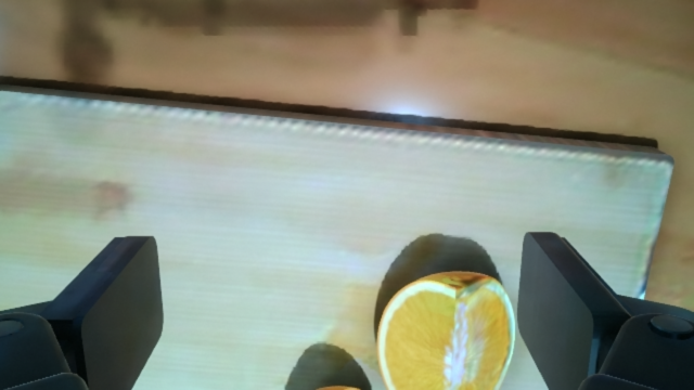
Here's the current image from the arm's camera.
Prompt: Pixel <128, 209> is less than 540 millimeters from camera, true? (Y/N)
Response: Y

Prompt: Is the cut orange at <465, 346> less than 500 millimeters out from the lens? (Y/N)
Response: Y

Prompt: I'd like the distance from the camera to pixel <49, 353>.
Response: Close to 78 millimeters.

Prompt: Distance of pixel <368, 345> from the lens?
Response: 312 millimeters or so.

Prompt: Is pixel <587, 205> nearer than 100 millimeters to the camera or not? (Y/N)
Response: N

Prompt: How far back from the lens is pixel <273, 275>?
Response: About 302 millimeters from the camera.

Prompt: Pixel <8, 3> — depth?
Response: Somewhere near 283 millimeters.

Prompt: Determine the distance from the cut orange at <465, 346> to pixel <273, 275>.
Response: Around 93 millimeters.

